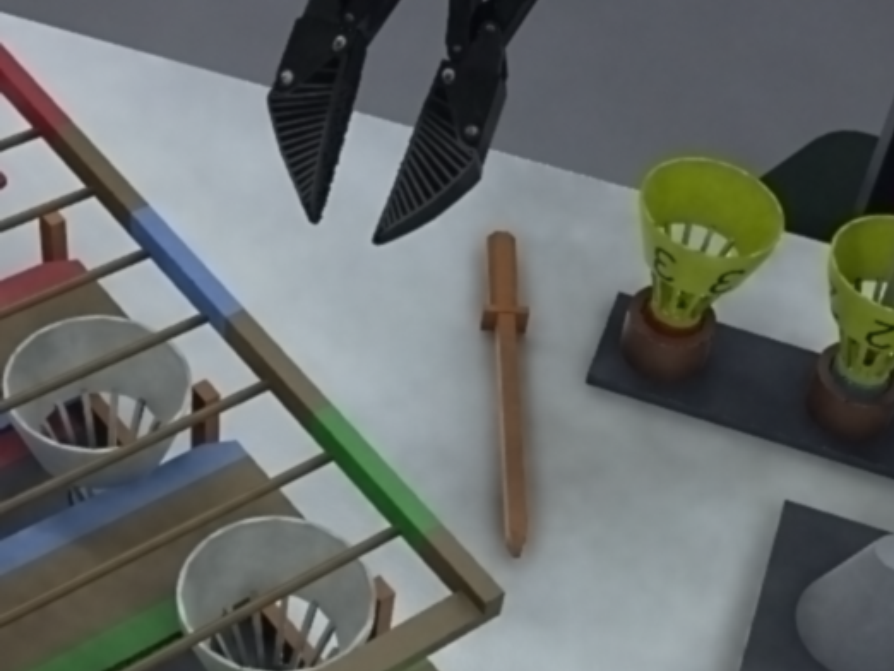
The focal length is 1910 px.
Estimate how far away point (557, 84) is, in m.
2.265
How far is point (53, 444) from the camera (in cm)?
66.4
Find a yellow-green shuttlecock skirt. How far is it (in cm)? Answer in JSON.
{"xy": [728, 199], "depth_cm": 87.6}
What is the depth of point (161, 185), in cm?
94.8
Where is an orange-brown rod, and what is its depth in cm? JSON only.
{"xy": [502, 264], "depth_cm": 92.8}
